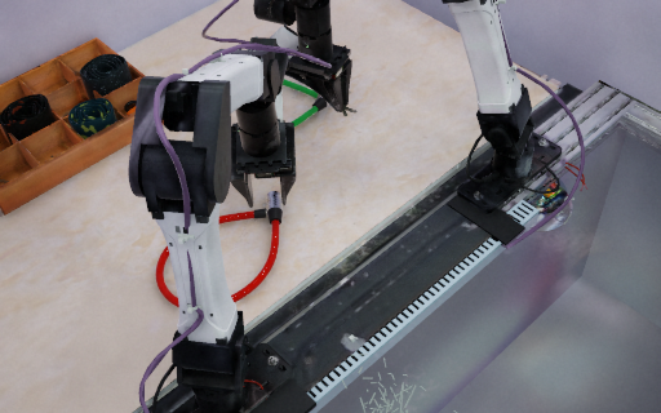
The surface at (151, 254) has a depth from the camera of 121 centimeters.
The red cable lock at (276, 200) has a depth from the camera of 124 centimeters.
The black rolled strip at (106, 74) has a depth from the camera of 142 centimeters.
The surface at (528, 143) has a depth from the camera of 123 centimeters.
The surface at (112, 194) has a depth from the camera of 130 centimeters.
